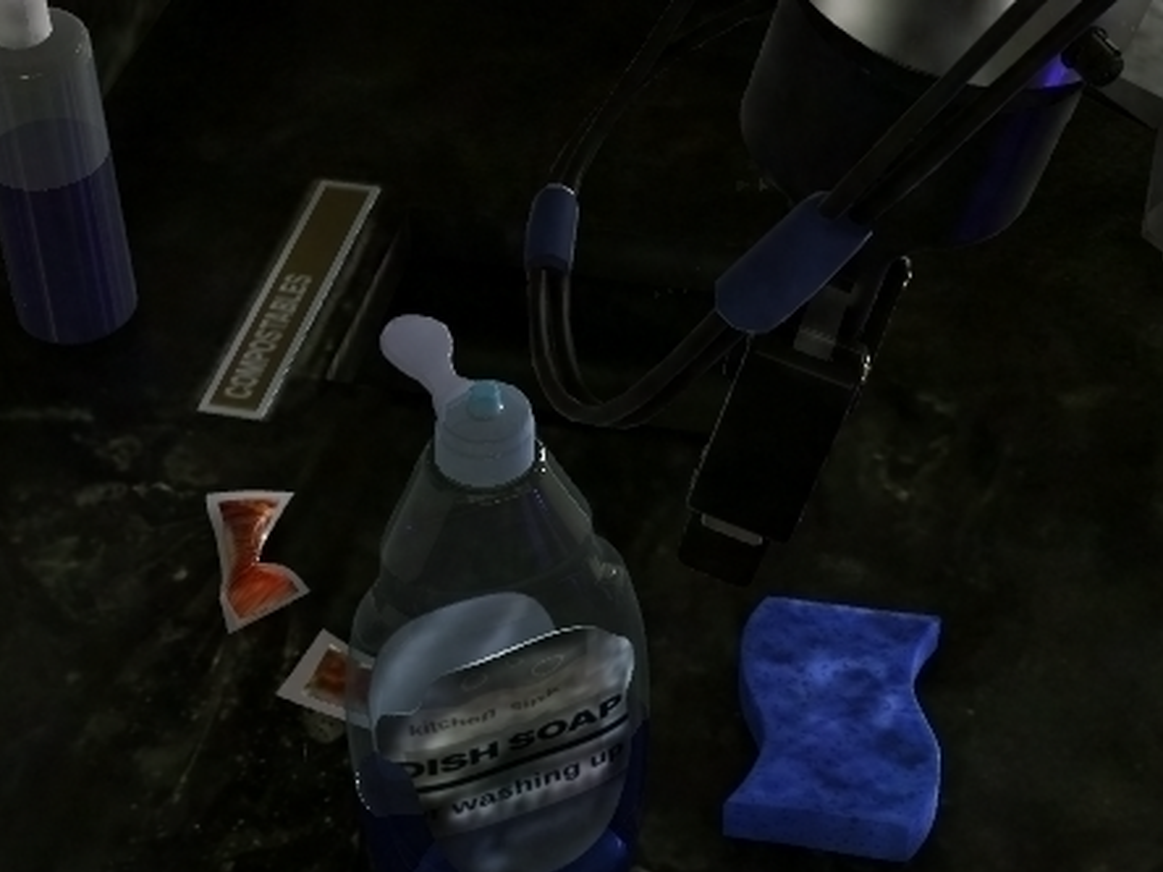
In the real world, how wide is the blue sponge at x=857, y=726 in m?
about 0.074 m

